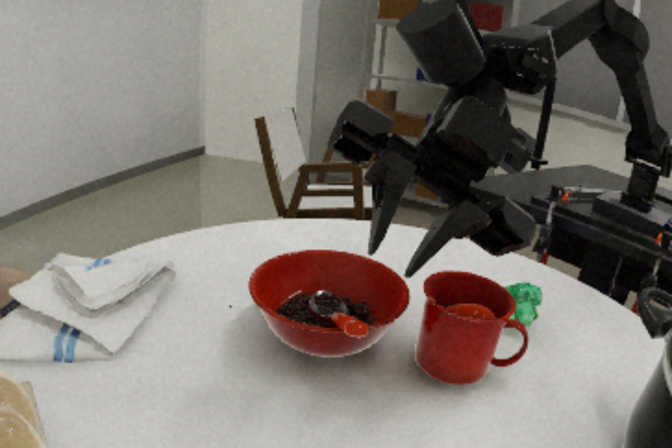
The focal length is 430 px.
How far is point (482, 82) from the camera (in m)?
0.343
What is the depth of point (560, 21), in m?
0.355
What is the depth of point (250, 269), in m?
0.572
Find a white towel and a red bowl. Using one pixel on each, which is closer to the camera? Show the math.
White towel: at (91, 317), depth ≈ 42.9 cm
Red bowl: at (380, 291), depth ≈ 47.9 cm
Depths: 42.9 < 47.9
Closer: white towel
